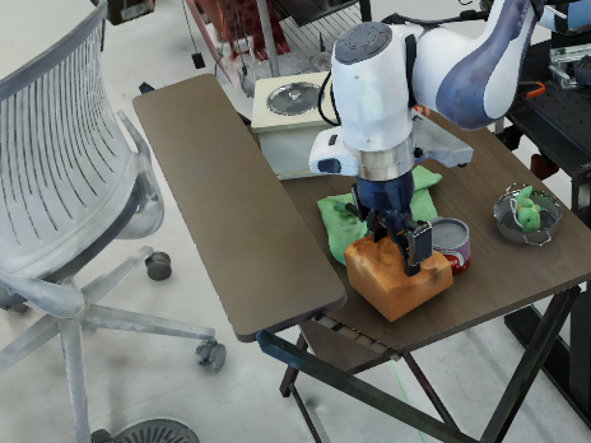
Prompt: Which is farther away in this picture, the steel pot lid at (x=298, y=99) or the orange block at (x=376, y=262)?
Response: the steel pot lid

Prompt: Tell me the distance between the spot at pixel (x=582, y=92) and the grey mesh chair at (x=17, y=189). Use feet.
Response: 3.4 ft

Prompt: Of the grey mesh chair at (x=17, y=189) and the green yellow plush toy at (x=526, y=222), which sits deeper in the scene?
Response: the grey mesh chair

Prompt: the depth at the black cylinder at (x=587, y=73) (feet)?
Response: 5.2 ft

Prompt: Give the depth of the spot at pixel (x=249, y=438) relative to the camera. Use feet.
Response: 6.9 ft

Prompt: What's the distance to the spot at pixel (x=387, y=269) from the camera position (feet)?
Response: 4.2 ft

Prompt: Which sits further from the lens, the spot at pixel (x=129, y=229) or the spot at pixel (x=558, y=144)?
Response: the spot at pixel (x=129, y=229)

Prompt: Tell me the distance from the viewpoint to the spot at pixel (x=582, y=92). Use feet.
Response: 5.4 ft

